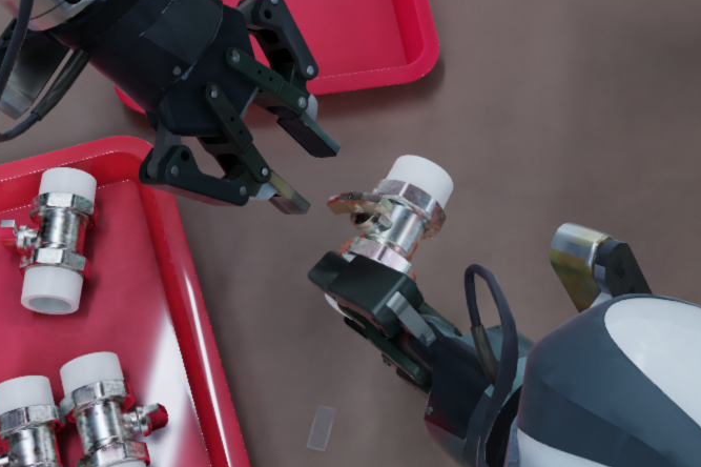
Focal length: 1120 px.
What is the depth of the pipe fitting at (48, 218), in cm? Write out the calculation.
Actual span: about 10.6 cm
Opposite edges: (36, 311), (55, 168)
Span in the image = sqrt((55 - 36)^2 + (311 - 168)^2) = 144 px
Depth = focal length * actual span / span in the image = 1120 * 10.6 / 144 = 82.4 cm
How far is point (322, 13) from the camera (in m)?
0.973
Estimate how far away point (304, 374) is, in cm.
82.2
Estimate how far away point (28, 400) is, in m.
0.754
